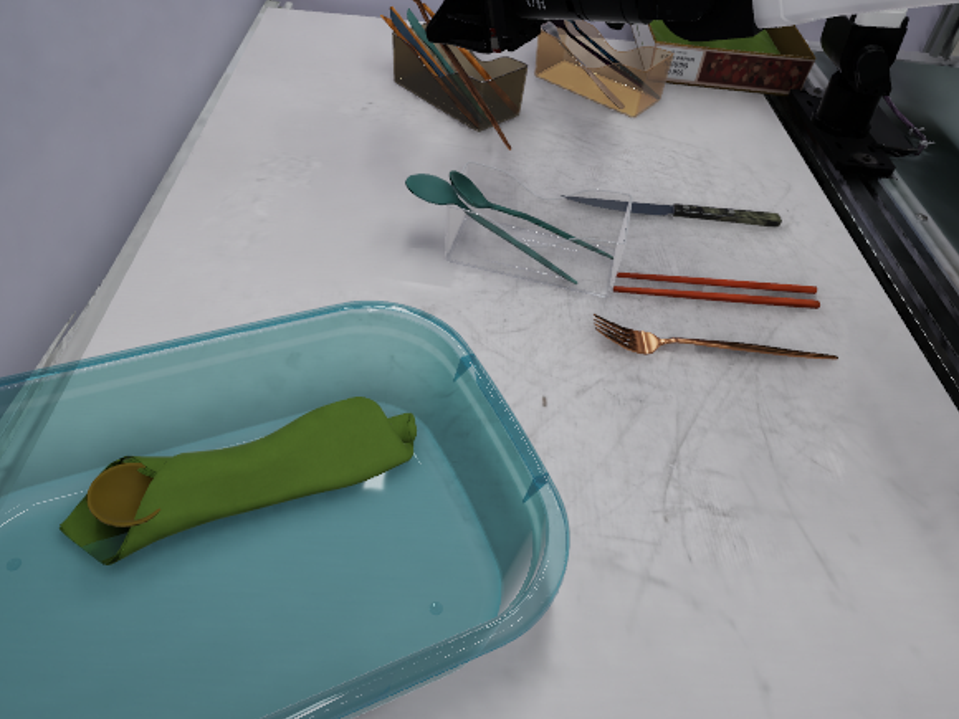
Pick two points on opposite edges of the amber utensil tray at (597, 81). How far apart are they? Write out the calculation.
Actual size ≈ 17.0 cm
Opposite edges: (537, 44), (662, 89)
Apparent size = sqrt((662 - 537)^2 + (89 - 44)^2) = 133 px
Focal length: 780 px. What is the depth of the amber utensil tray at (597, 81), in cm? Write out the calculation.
Depth = focal length * actual size / apparent size = 780 * 17.0 / 133 = 99.7 cm
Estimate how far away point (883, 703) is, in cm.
45.2
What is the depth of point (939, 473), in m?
0.59
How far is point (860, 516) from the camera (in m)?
0.55
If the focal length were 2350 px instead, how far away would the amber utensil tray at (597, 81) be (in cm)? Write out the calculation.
Depth = focal length * actual size / apparent size = 2350 * 17.0 / 133 = 300.4 cm
